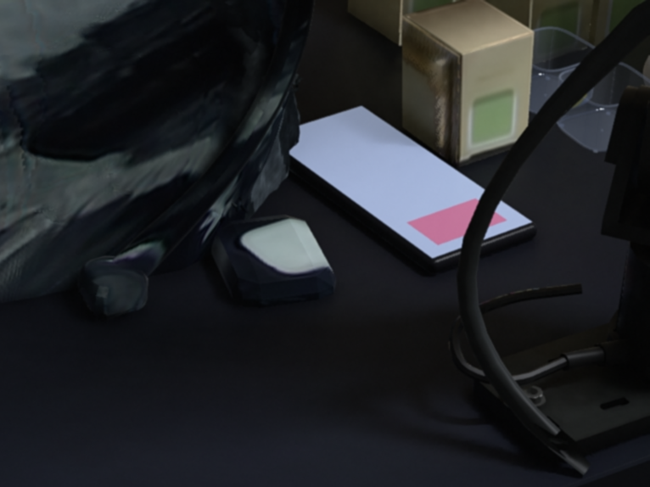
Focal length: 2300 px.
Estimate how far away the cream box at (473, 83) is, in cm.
127.6
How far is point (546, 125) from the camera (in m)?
1.001
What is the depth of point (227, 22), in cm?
112.4
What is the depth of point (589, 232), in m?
1.204
